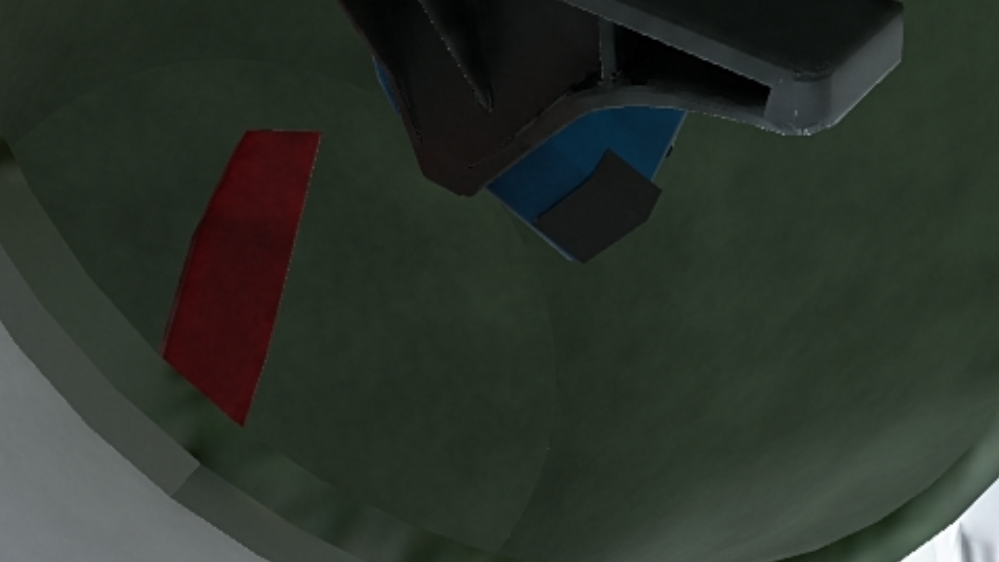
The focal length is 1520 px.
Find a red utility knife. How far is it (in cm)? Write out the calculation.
Pixel: (225, 356)
Opposite edges: (187, 251), (284, 280)
Apparent size = √((284 - 187)² + (280 - 251)²) = 101 px
Physical size ≈ 2.6 cm
Depth = focal length · physical size / apparent size = 1520 · 2.6 / 101 = 39.1 cm
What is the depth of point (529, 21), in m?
0.236
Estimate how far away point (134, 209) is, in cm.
40.4
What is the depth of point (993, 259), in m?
0.335
